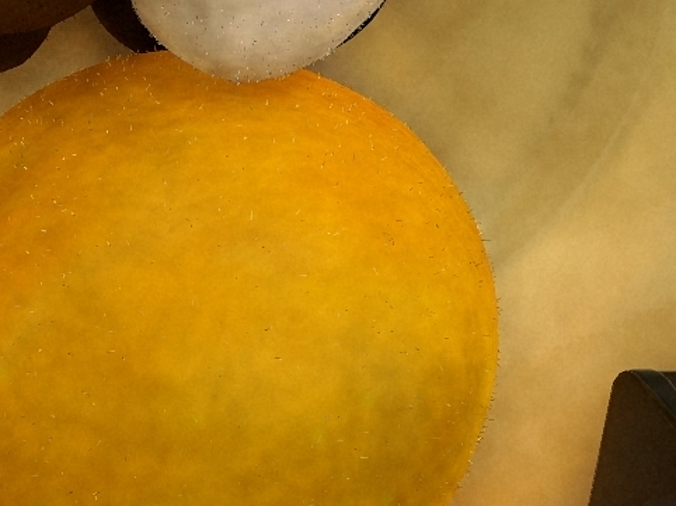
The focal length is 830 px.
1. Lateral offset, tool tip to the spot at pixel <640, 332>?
right: 5 centimeters
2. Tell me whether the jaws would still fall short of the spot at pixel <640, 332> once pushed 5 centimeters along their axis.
no
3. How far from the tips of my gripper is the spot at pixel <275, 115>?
around 3 centimeters
